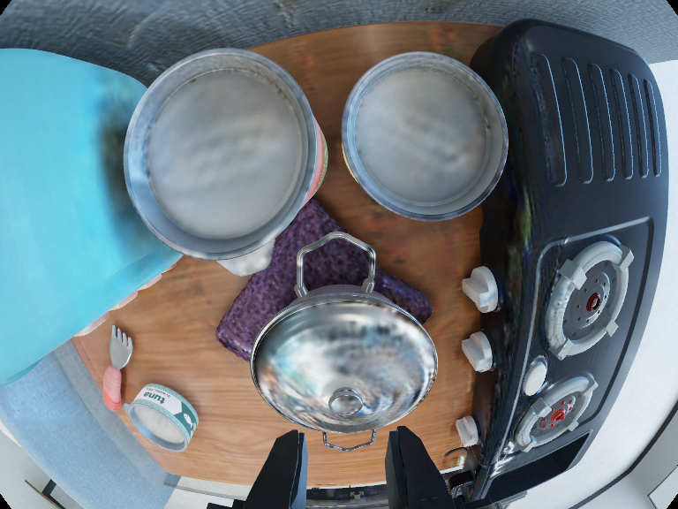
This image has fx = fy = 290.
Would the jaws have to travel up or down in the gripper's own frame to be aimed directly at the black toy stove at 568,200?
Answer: To aim directly at the black toy stove at 568,200, the end effector must shift, in its own frame, up.
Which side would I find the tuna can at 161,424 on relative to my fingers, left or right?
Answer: The lateral correction needed for the tuna can at 161,424 is to the left.
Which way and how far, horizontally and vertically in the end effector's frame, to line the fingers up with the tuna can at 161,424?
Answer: In the tool frame, pointing the fingers straight at the tuna can at 161,424 calls for a shift of 165 mm left and 100 mm down.
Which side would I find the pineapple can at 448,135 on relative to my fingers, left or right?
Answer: The lateral correction needed for the pineapple can at 448,135 is to the right.
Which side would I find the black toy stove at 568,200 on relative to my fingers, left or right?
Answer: The lateral correction needed for the black toy stove at 568,200 is to the right.
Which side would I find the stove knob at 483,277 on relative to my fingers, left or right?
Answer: The lateral correction needed for the stove knob at 483,277 is to the right.
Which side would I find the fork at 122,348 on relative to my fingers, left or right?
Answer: The lateral correction needed for the fork at 122,348 is to the left.
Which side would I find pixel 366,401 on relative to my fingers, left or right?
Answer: The lateral correction needed for pixel 366,401 is to the right.
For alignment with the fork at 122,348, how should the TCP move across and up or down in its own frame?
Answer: To center the fork at 122,348 on the tool axis, the gripper moves 196 mm left and 31 mm down.
